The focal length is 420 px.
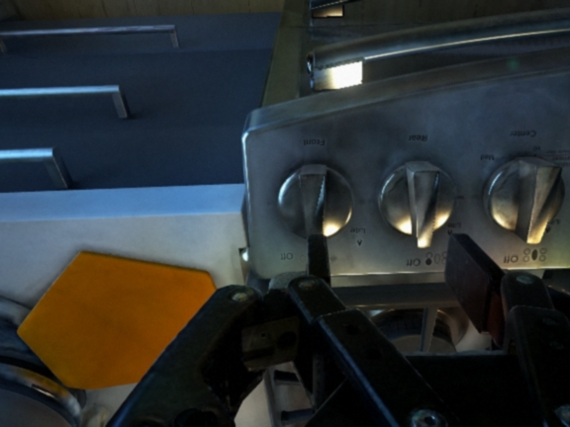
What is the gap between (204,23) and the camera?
941mm

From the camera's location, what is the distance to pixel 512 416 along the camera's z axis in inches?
3.01

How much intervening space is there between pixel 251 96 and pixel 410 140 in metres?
0.340

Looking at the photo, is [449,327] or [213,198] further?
[449,327]

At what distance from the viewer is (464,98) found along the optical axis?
0.267m

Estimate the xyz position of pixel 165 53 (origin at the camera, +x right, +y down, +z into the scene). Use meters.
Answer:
(-0.208, -0.280, 0.758)

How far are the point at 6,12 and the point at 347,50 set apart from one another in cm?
109.5

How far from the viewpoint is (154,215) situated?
32.8 cm

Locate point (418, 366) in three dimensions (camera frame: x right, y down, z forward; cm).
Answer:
(2.9, 3.4, 9.1)

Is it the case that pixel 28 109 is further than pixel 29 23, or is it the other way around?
pixel 29 23

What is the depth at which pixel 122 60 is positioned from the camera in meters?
0.738

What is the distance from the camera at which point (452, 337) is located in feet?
1.418

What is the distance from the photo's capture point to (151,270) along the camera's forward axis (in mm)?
355

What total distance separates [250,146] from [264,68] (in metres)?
0.418

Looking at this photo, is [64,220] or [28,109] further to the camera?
[28,109]

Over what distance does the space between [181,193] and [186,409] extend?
0.931 feet

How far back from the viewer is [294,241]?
0.302 m
